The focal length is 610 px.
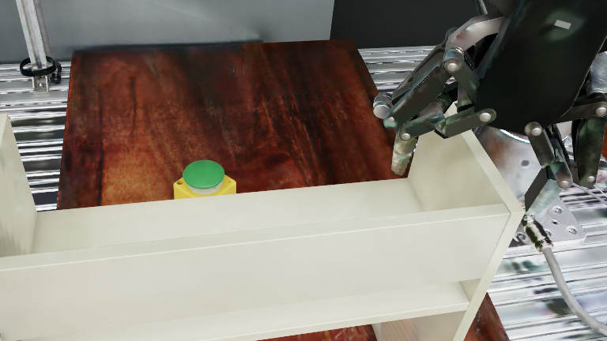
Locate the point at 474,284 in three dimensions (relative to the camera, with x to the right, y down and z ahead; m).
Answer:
(0.150, 0.100, 0.532)

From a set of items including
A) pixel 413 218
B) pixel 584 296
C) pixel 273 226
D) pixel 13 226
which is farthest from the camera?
pixel 584 296

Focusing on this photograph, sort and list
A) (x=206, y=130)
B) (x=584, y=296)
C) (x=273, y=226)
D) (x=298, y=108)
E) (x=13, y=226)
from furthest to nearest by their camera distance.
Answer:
(x=298, y=108), (x=206, y=130), (x=584, y=296), (x=273, y=226), (x=13, y=226)

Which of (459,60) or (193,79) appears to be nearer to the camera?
(459,60)

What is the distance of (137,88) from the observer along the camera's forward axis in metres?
1.190

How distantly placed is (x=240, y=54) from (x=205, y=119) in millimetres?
239

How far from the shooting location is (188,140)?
108.7cm

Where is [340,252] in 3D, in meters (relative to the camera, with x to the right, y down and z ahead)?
(0.027, 0.061, 0.452)

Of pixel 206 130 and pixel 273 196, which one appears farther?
pixel 206 130

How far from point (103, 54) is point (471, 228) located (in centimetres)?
101.2

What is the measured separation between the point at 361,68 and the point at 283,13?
0.208 meters

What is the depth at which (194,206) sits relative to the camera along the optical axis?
0.602 m

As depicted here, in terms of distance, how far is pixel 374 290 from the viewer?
495 millimetres

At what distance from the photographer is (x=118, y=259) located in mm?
406

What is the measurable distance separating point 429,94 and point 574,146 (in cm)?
11.2

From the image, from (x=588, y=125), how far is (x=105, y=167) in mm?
819

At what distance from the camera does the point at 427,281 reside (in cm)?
50.3

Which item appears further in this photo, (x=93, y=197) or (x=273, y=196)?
(x=93, y=197)

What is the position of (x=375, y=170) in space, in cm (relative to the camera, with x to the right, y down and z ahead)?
(12.7, 0.1, 106.8)

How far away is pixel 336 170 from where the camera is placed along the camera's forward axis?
1.061m

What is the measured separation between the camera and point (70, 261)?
39.9 cm

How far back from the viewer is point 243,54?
4.316 feet

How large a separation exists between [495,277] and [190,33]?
0.799m
